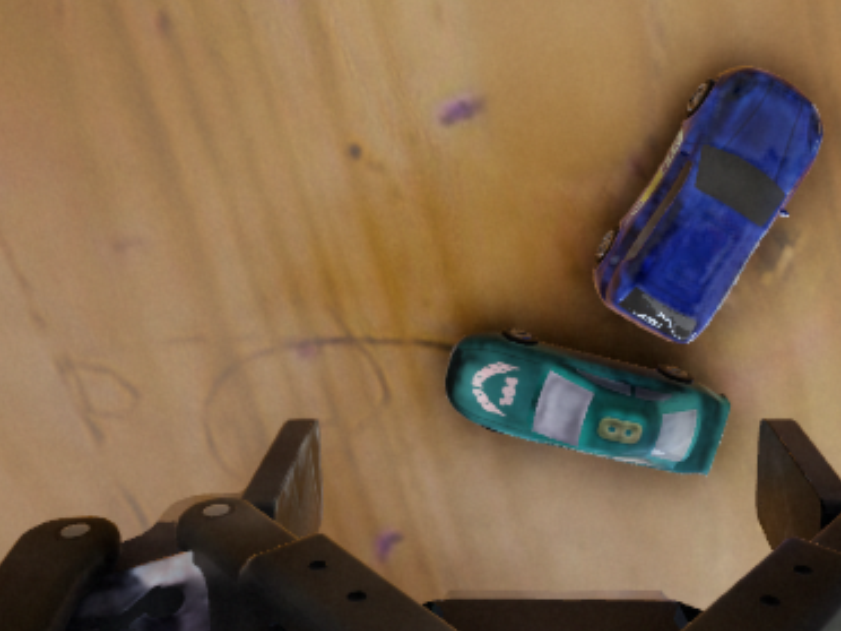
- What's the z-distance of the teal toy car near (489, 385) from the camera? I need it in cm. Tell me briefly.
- 22.9 cm, roughly.
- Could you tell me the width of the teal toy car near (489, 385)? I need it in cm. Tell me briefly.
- About 2.4 cm.
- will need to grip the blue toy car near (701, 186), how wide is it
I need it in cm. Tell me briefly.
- 3.0 cm wide.
